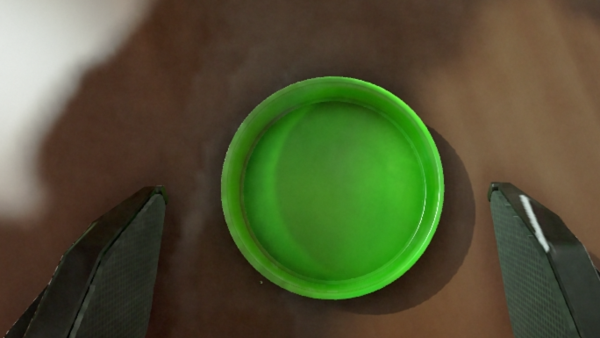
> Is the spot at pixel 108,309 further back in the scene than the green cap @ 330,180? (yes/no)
no
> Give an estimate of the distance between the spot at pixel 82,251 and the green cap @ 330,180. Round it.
roughly 0.06 m
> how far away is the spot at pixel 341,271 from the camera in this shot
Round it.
roughly 0.13 m
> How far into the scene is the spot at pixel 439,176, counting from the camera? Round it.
roughly 0.12 m
